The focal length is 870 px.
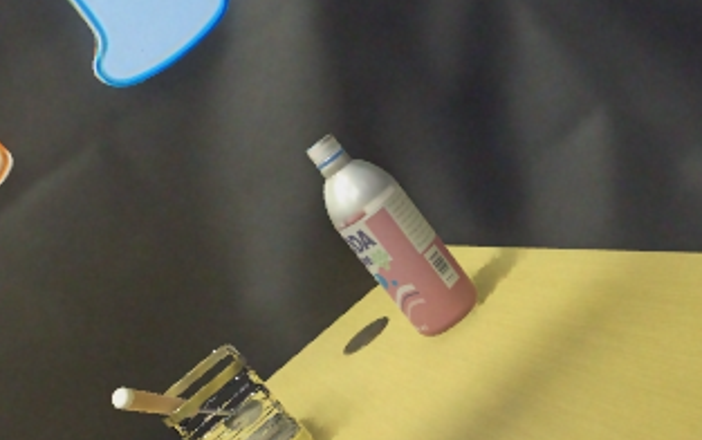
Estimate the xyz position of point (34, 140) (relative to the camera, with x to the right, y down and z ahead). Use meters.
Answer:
(-0.338, -0.086, 0.982)

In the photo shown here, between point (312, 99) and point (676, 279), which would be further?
point (312, 99)

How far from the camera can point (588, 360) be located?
52.3 centimetres

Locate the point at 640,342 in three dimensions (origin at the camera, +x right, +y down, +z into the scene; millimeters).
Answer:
(171, 72, 498)

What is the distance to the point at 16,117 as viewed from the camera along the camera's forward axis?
97.6 cm

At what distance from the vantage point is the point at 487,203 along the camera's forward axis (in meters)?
1.10

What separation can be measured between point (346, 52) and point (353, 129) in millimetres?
90

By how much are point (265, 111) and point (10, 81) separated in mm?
268

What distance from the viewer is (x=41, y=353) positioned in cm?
99.8

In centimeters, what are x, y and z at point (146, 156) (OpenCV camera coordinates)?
(-22.6, -7.2, 100.7)

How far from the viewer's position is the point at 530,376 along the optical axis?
0.56 metres

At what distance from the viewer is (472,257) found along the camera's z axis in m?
0.89

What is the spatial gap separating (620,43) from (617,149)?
14.1 cm

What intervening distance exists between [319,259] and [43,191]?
1.013ft

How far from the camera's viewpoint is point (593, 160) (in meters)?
1.13

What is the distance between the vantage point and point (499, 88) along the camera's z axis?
3.710 feet

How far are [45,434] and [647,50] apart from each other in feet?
2.85

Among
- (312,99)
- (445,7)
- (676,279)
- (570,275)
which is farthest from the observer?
(445,7)

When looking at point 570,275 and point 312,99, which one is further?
point 312,99

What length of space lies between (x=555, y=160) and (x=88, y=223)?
58.2cm

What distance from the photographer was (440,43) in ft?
3.60

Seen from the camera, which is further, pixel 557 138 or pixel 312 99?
pixel 557 138

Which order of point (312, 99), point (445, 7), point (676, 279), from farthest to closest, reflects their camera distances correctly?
point (445, 7), point (312, 99), point (676, 279)
